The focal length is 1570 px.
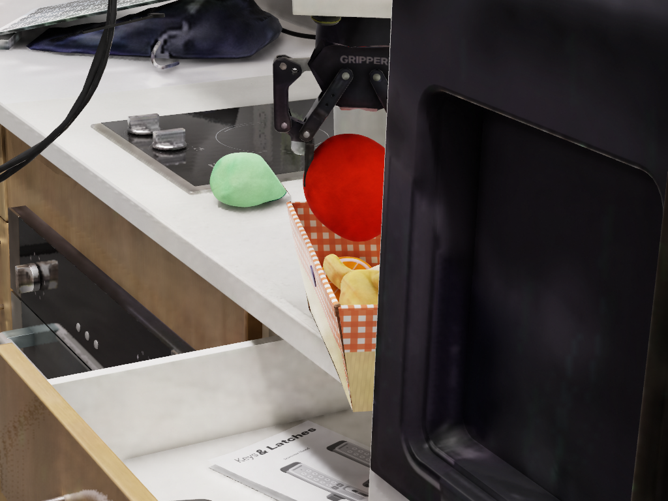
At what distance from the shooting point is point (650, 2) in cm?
71.6

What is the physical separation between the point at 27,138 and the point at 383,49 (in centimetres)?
90.8

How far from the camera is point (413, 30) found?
0.893 metres

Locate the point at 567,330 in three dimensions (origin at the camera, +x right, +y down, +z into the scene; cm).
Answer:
(12.9, 4.4, 87.1)

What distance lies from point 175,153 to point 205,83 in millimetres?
372

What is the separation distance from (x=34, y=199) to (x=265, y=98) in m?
0.344

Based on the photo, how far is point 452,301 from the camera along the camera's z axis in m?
0.946

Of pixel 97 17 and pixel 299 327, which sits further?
pixel 97 17

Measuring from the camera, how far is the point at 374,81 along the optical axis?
1243 mm

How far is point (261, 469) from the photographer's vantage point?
1.478 m

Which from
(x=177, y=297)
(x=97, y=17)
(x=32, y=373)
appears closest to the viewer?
(x=32, y=373)

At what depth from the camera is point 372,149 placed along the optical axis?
1.255m

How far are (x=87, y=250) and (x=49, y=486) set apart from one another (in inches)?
25.32

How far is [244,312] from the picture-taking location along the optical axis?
5.174 feet

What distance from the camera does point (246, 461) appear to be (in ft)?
4.894

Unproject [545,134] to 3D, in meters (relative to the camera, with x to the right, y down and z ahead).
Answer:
(0.117, -0.064, 0.864)

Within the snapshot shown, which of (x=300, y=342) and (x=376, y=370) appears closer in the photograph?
(x=376, y=370)
